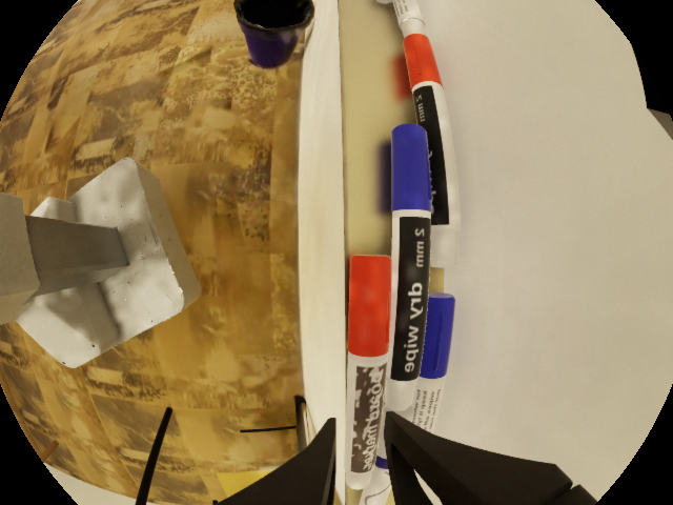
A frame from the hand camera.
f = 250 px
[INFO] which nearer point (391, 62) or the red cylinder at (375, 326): the red cylinder at (375, 326)
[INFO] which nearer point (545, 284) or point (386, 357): point (545, 284)
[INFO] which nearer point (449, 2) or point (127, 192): point (449, 2)
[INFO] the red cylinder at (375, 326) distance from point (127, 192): 778mm
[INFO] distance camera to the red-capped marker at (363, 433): 95mm
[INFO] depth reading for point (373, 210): 113mm
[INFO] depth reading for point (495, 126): 83mm
